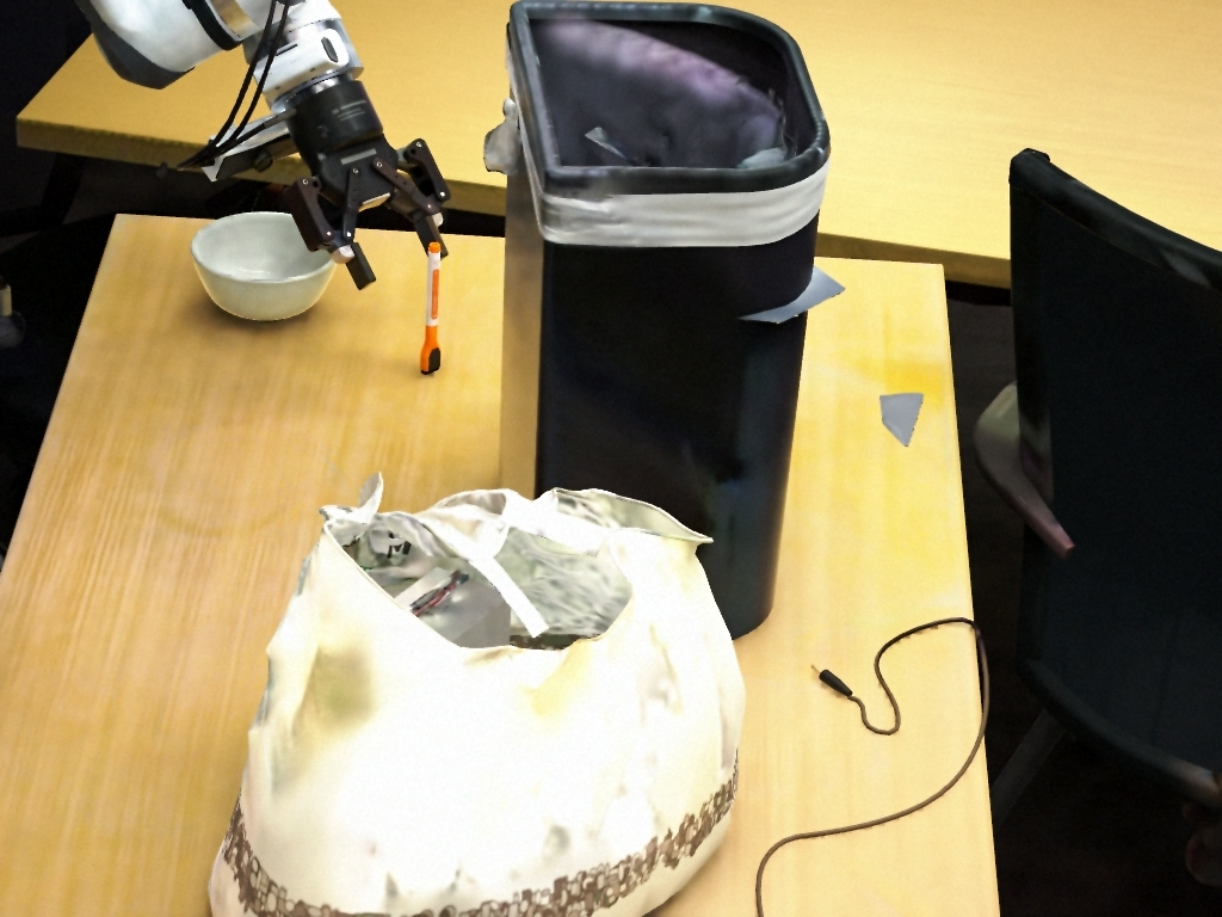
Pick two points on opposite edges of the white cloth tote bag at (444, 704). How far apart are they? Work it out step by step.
Actual size ≈ 33.2 cm
Opposite edges: (263, 692), (742, 726)
Size in pixels = √((742 − 263)² + (726 − 692)²) = 480 px
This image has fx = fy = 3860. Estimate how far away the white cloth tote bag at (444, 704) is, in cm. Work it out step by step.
Depth = focal length × actual size / size in pixels = 3860 × 33.2 / 480 = 267.0 cm
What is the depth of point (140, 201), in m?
5.17
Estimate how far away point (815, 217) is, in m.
2.82
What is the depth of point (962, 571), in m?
3.07
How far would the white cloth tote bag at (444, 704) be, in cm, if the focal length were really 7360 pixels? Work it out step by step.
Depth = focal length × actual size / size in pixels = 7360 × 33.2 / 480 = 509.1 cm
